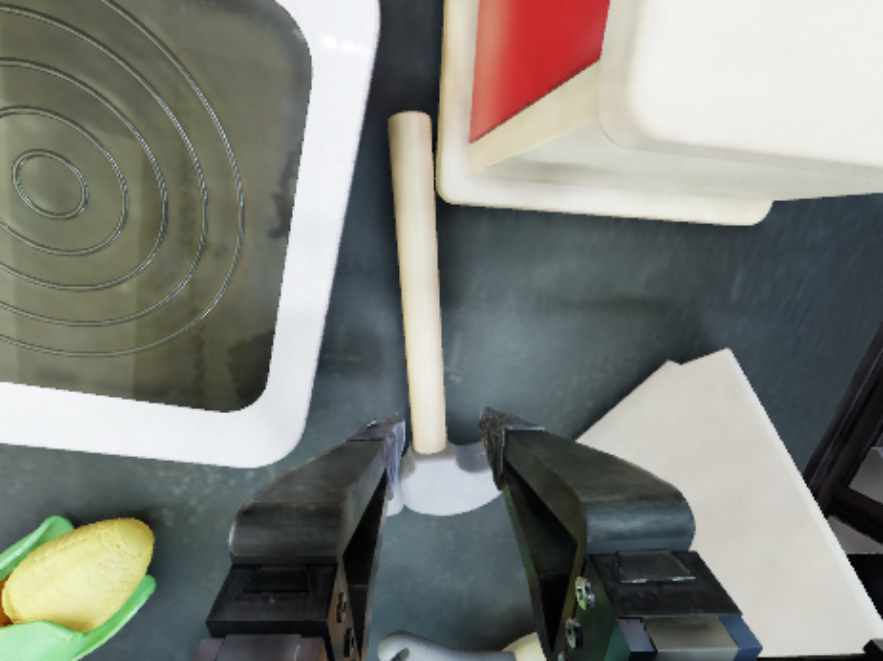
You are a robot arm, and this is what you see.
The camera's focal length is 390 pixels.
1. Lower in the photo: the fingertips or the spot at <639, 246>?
In the photo, the fingertips appear lower than the spot at <639, 246>.
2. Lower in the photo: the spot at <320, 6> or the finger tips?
The finger tips are lower in the photo.
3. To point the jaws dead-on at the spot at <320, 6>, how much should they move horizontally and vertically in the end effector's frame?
The gripper should go 32 millimetres to the left and 119 millimetres up.
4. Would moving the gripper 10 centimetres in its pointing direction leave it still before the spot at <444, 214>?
no
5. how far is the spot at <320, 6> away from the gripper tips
Estimated at 123 millimetres.
